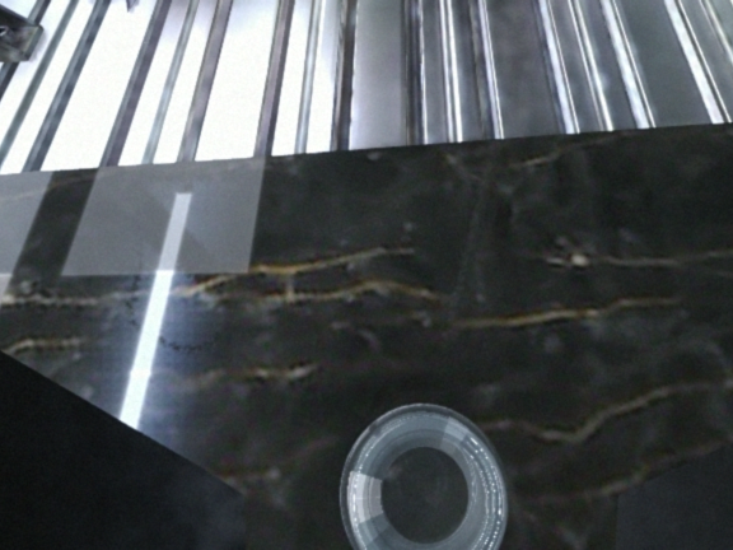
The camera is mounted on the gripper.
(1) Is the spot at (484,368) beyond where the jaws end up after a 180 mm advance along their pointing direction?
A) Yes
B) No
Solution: B) No
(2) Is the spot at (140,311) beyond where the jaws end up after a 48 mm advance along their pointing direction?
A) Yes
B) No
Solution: A) Yes
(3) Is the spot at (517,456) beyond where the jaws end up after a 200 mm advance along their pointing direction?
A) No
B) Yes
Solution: A) No
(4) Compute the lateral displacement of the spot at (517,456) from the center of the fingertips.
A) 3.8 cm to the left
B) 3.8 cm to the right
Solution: B) 3.8 cm to the right
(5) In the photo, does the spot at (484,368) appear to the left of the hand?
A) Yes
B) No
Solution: B) No
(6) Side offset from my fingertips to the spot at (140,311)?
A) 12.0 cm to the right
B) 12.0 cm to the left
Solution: B) 12.0 cm to the left
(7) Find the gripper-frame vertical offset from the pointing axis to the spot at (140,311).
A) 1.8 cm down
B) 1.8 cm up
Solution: B) 1.8 cm up
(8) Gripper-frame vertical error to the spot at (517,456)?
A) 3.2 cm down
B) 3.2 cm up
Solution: A) 3.2 cm down
